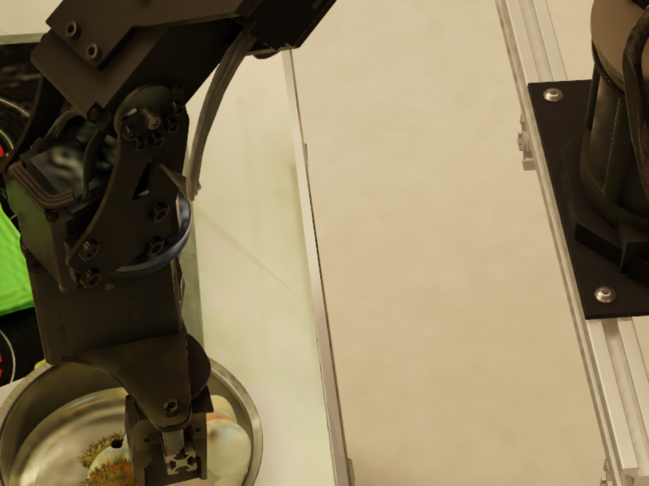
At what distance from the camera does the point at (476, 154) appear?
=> 183.4 cm
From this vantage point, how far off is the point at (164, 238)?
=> 62.0 cm
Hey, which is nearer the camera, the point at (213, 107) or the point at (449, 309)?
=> the point at (213, 107)
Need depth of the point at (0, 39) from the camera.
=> 91.3 cm
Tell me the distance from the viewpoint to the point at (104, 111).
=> 56.9 cm
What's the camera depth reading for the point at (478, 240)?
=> 176.3 cm
